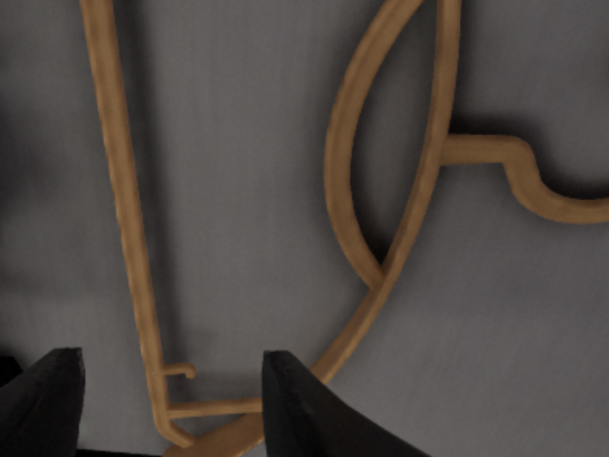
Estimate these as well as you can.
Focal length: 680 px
From the lens, the point at 178,395 is about 34.0 cm away.
Weighing the point at 8,13 against the point at 313,448 for camera distance, the nearer is the point at 313,448.
Comparing how far the point at 350,439 and the point at 502,340 are from the camera, the nearer is the point at 350,439.
From where the picture was taken, the point at 443,285 is about 29.5 cm away.
From the lens, the point at 61,278 is about 28.4 cm away.
The actual distance between the point at 350,439 and the point at 178,395 is close to 26.6 cm.
